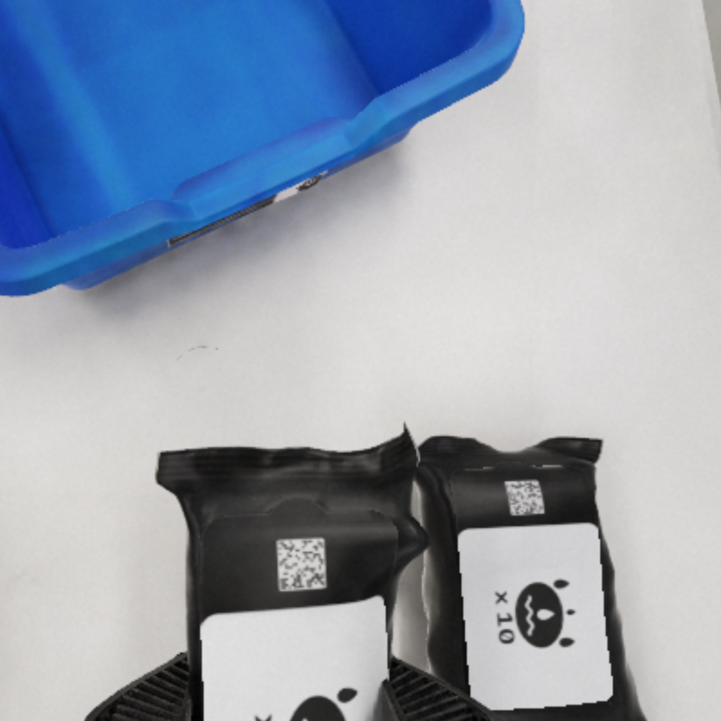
The z-distance from the camera to the surface at [491, 69] is 8.6 inches.
The extra depth of the surface at [687, 483] over the surface at [541, 554] is 2.4 inches.
The surface at [606, 682] has a depth from the camera of 8.5 inches.
